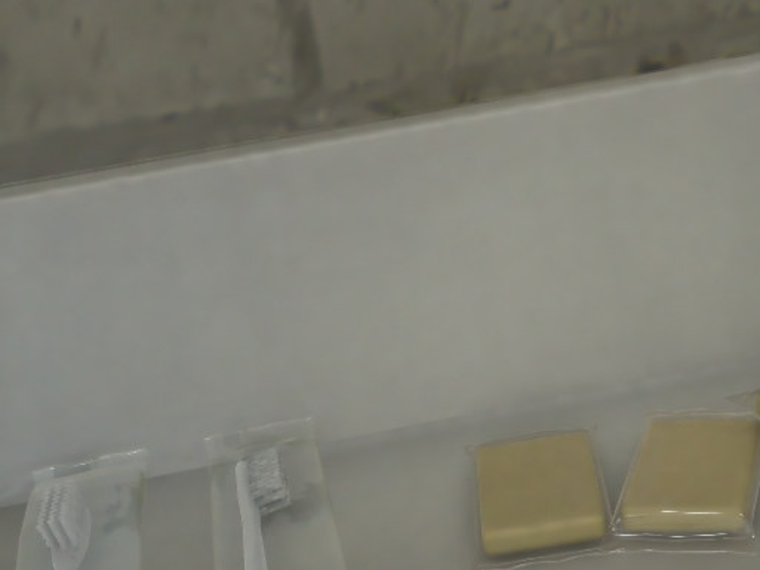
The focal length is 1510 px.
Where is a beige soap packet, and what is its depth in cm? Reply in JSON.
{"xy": [529, 477], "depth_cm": 42.6}
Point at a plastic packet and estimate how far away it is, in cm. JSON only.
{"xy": [704, 489], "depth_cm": 40.7}
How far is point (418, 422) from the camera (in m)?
0.490
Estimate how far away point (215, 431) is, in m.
0.478
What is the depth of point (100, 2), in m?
0.436
